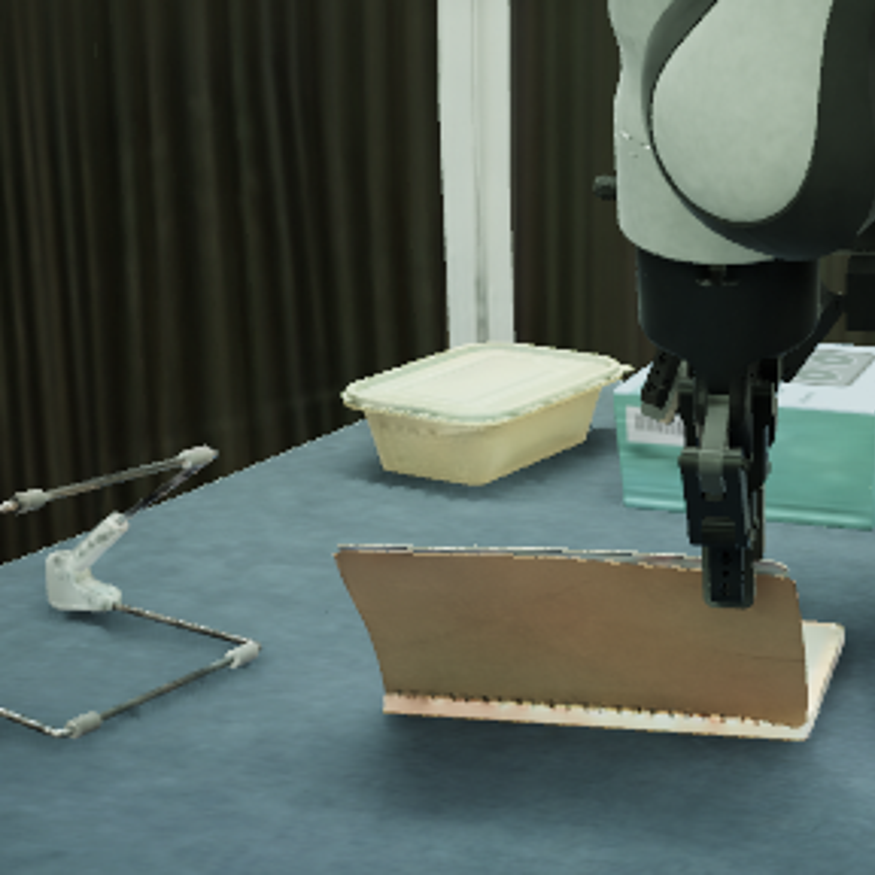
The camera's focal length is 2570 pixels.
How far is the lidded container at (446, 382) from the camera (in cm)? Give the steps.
Physical span: about 16.3 cm
Edges: (350, 382), (600, 382)
Span in pixels = 600 - 350 = 250 px
Depth = focal length * physical span / span in pixels = 2570 * 16.3 / 250 = 167.6 cm
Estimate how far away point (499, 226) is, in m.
2.176
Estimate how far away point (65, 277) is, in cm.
197.5
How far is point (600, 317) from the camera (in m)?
2.227
